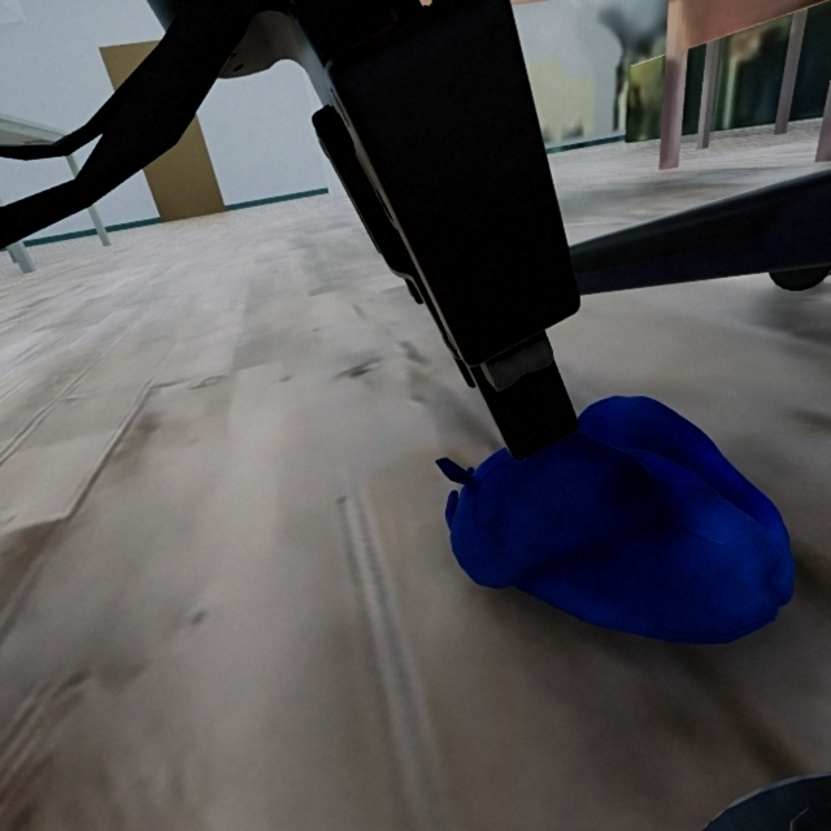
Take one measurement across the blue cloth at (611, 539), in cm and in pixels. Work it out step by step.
Actual size ≈ 12.6 cm
Edge pixels: (485, 586), (755, 488)
Size in pixels = √((755 - 485)² + (586 - 488)²) = 287 px
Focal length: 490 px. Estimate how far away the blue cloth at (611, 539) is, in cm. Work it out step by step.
Distance from the camera = focal length · actual size / size in pixels = 490 · 12.6 / 287 = 21.5 cm
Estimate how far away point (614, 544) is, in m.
0.214
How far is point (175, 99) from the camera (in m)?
0.080
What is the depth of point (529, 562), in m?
0.212
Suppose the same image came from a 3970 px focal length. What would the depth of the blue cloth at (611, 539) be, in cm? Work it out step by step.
Distance from the camera = focal length · actual size / size in pixels = 3970 · 12.6 / 287 = 174.3 cm
